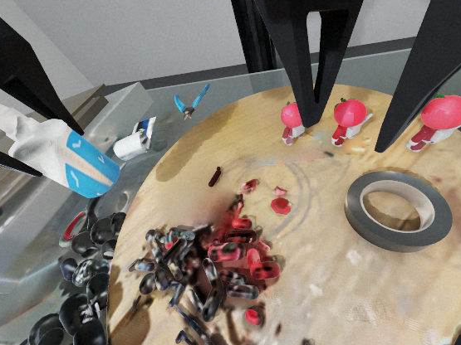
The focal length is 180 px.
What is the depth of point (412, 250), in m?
0.12
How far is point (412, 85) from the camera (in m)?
0.06
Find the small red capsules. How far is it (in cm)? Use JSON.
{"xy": [257, 267], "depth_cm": 14.5}
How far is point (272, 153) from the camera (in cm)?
22.6
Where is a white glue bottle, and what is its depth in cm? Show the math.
Pixel: (65, 152)
Edges: (49, 178), (75, 131)
Span in pixels = √((75 - 49)² + (178 - 131)²) = 54 px
Real span ≈ 4.6 cm
Distance from the camera = focal length · real span / span in pixels = 180 · 4.6 / 54 = 15.3 cm
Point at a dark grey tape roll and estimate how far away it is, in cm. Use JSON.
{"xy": [436, 225], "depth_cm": 12.2}
